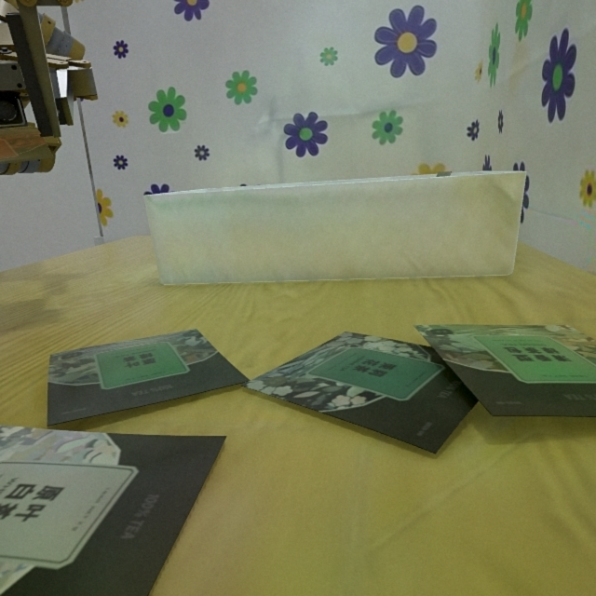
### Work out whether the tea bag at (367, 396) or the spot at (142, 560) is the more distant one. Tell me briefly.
It would be the tea bag at (367, 396).

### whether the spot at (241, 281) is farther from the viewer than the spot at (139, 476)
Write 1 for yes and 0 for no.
1

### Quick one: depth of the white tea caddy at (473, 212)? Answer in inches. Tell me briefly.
About 13.9 inches.

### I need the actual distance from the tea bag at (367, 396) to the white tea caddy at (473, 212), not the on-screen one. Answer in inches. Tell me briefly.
Approximately 9.1 inches.

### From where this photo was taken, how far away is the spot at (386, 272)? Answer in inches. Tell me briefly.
The depth is 14.8 inches.

